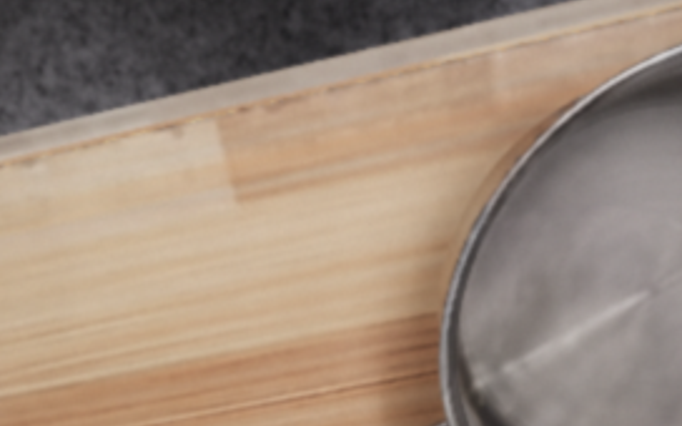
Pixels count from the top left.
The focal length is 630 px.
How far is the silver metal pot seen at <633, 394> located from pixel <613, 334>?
1.6cm.
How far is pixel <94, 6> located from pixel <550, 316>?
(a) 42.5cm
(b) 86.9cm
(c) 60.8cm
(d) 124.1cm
c
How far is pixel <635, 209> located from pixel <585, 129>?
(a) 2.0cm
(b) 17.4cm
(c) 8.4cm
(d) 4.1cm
a
